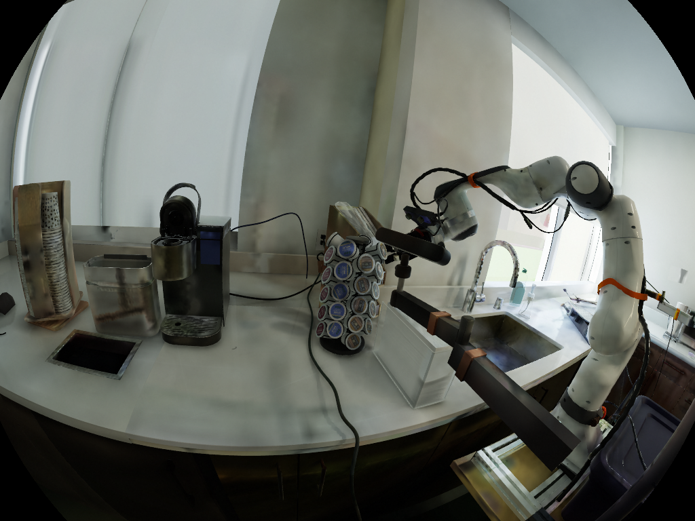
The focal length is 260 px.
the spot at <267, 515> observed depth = 0.54 m
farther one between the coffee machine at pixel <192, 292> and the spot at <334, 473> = The coffee machine at pixel <192, 292>
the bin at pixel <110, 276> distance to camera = 0.53 m
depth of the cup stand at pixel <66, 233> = 0.51 m
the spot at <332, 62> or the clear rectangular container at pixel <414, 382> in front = The clear rectangular container at pixel <414, 382>
